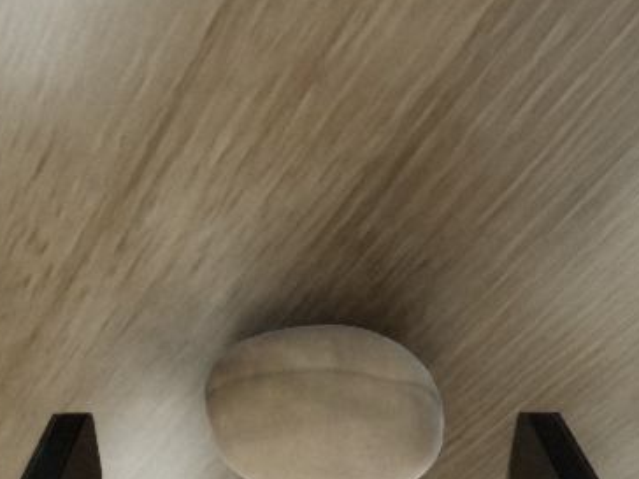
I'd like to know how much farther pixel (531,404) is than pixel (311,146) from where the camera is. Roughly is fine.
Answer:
Roughly 0.04 meters.
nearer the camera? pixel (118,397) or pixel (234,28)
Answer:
Pixel (234,28).
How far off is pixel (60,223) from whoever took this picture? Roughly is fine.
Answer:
Roughly 0.13 meters.
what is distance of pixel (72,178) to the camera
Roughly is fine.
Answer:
Roughly 0.13 meters.
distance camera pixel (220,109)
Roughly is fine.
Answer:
Roughly 0.12 meters.
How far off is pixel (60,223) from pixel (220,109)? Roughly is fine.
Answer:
Roughly 0.05 meters.
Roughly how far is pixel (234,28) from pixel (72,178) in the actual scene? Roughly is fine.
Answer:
Roughly 0.05 meters.
